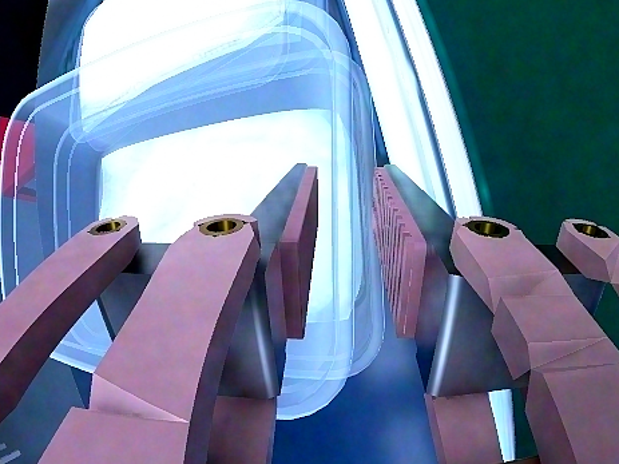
Input: What's the depth to the point at <498, 23>?
A: 16.6 cm B: 10.5 cm C: 4.2 cm D: 6.7 cm
Output: A
Input: How far back from the lens is the point at <177, 340>?
A: 1.3 cm B: 2.5 cm
Output: B
Input: How far into the scene is the point at <570, 100>, counting from the camera?
A: 28.8 cm B: 15.6 cm
Output: B
